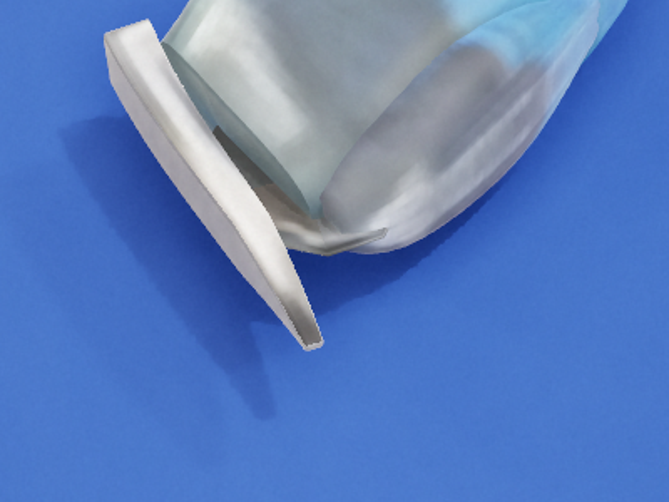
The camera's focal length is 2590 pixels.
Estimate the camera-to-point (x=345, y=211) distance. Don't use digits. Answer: thirty-six centimetres
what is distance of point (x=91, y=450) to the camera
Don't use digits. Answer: thirty-six centimetres
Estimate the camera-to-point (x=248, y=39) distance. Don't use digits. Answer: thirty-seven centimetres
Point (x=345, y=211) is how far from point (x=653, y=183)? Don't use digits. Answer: six centimetres
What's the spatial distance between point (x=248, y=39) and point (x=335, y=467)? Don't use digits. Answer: six centimetres
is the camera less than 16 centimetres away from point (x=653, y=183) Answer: no
